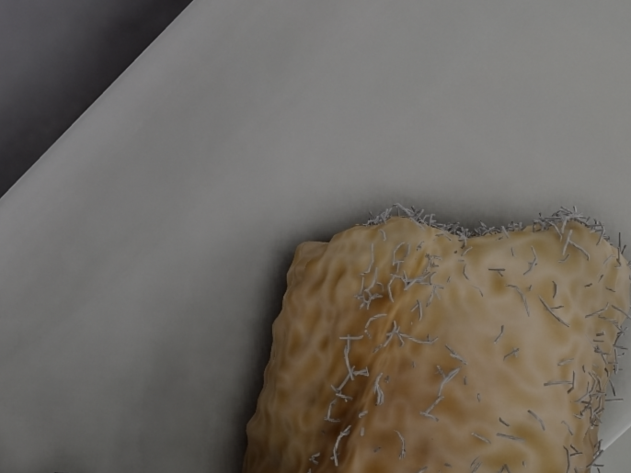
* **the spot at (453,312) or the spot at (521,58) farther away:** The spot at (521,58)
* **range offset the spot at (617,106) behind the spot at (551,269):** 3 cm
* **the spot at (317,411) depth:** 9 cm
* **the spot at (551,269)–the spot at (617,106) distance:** 5 cm
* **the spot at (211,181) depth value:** 12 cm
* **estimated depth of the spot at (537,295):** 8 cm
